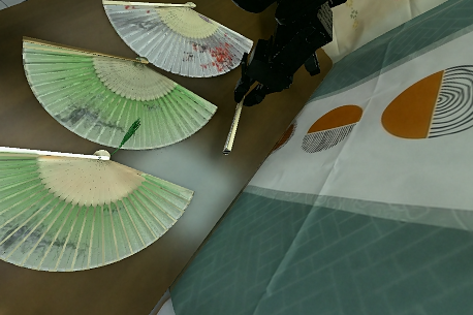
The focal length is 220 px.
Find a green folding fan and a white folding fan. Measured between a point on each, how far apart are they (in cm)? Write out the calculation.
Green folding fan: pixel (111, 96), depth ≈ 45.2 cm
White folding fan: pixel (232, 133), depth ≈ 45.7 cm
Difference across the image ≈ 26.4 cm
Depth difference = 45.7 - 45.2 = 0.5 cm
Distance = √(difference across the image² + depth difference²) = √(26.4² + 0.5²) = 26.4 cm
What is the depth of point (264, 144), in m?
0.607
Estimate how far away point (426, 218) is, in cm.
21.5
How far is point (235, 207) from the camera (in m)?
0.506
